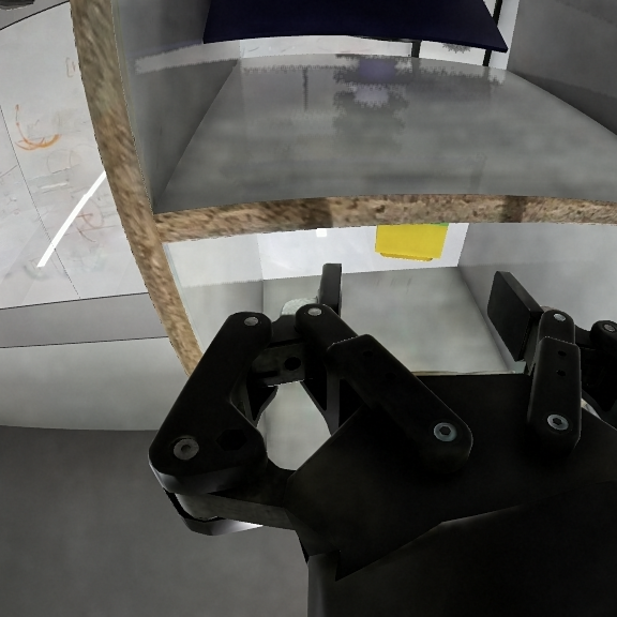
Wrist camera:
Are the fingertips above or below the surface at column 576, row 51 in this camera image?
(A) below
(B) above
A
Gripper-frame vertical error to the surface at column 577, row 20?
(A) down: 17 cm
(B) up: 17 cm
B
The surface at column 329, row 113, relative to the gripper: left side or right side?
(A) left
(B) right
A
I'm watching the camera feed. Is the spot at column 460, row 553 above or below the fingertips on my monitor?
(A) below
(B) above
A
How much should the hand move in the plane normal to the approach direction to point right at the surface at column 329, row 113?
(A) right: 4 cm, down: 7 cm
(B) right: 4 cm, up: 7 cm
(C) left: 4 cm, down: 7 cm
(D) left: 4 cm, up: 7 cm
D
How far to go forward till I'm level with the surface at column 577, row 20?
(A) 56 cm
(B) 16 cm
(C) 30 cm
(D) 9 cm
B
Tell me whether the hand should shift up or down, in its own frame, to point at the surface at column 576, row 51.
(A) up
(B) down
A
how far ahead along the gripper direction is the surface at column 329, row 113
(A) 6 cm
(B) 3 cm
A
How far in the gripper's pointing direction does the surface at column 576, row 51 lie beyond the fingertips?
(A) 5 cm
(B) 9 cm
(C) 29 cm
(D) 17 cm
D
